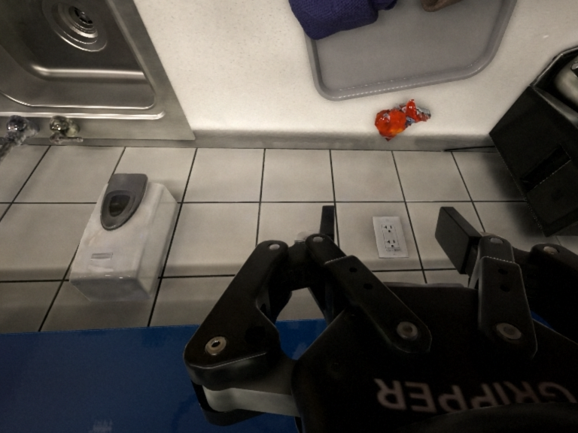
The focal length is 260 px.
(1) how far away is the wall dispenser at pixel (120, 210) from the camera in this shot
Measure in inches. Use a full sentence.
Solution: From the lens, the wall dispenser at pixel (120, 210) is about 23.7 inches away.
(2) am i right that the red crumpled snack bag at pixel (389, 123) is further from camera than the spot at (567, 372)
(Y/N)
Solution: Y.
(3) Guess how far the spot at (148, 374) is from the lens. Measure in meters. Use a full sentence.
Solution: From the viewpoint of this photo, the spot at (148, 374) is 0.206 meters away.
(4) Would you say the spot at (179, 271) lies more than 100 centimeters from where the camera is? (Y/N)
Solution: N.
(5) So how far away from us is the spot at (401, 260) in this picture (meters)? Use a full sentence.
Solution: The camera sees the spot at (401, 260) at a depth of 0.615 meters.
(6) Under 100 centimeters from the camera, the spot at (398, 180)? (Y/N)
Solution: Y.
